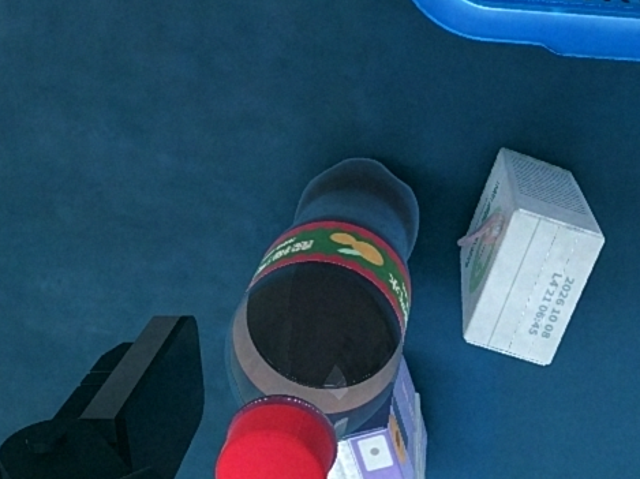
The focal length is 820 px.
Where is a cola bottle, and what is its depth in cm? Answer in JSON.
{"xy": [348, 343], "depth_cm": 26.3}
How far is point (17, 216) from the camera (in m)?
0.457
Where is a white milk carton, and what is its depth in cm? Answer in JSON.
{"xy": [524, 266], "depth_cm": 34.4}
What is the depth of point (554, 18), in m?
0.310
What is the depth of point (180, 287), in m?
0.468
